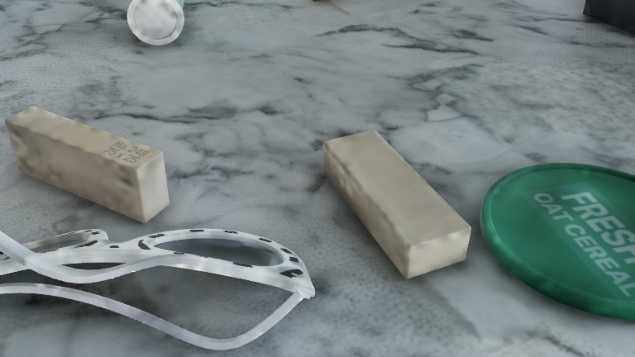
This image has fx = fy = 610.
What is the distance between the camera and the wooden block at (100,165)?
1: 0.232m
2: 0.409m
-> 1
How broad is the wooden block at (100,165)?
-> 0.029m
